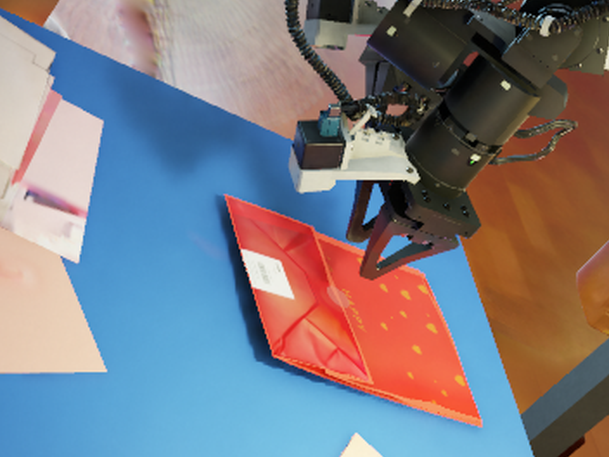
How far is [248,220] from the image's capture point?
3.171 ft

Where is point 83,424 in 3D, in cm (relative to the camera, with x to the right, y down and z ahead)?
(-13.7, 12.2, 72.2)

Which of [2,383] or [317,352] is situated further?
[317,352]

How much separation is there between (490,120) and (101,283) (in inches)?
11.80

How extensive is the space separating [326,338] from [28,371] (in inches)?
10.42

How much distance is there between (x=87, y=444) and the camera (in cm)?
71.3

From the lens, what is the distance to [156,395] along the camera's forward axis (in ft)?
2.553

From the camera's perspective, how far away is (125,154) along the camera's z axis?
949 mm

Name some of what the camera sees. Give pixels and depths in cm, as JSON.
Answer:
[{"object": "red gift bag", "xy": [384, 338], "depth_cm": 98.2}]

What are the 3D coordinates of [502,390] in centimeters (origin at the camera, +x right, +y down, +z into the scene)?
(18.0, 14.7, 105.2)

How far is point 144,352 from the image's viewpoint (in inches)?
31.50

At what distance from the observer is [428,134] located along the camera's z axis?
84.9 cm

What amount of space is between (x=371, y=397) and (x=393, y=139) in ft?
0.681

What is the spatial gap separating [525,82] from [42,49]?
410 millimetres

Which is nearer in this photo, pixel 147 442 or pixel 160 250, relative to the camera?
pixel 147 442

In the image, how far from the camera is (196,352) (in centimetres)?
83.3

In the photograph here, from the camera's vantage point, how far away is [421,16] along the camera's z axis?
0.811 metres
